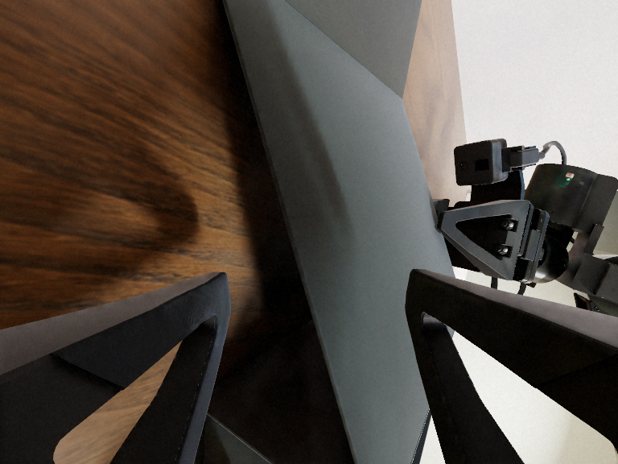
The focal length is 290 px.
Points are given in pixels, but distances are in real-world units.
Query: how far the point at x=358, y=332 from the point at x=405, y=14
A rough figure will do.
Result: 0.23 metres
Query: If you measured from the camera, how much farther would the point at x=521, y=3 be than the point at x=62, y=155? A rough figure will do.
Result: 0.30 metres
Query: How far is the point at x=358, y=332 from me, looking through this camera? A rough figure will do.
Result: 0.10 metres
